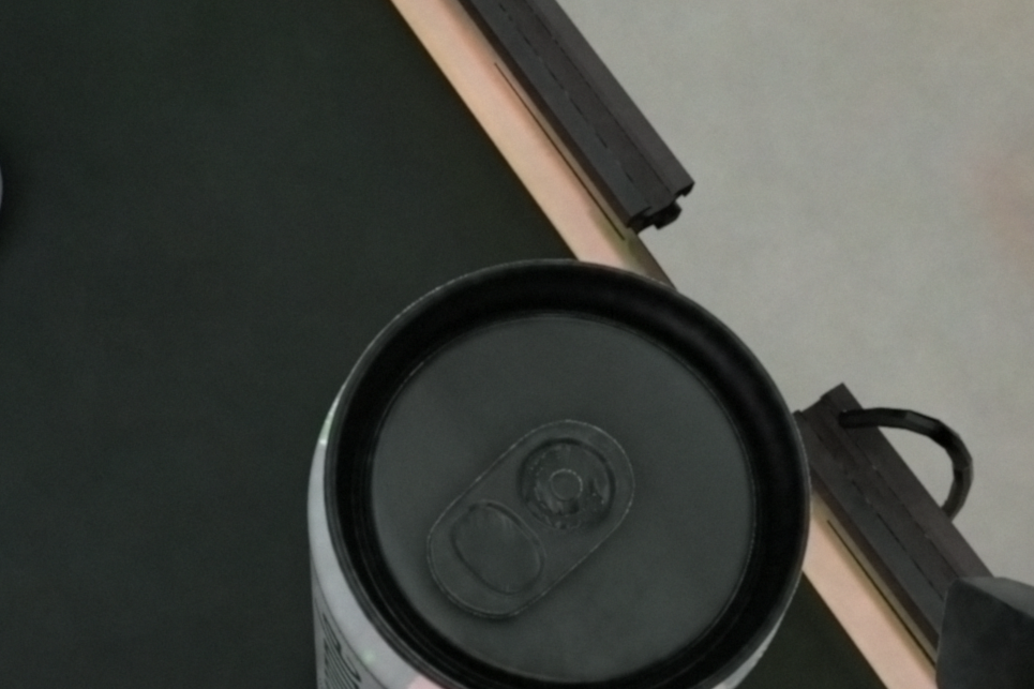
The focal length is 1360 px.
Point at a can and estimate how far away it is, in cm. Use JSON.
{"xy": [597, 600], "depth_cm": 14.8}
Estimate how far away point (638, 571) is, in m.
0.149
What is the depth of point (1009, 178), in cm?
133.0
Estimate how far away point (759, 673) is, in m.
0.301
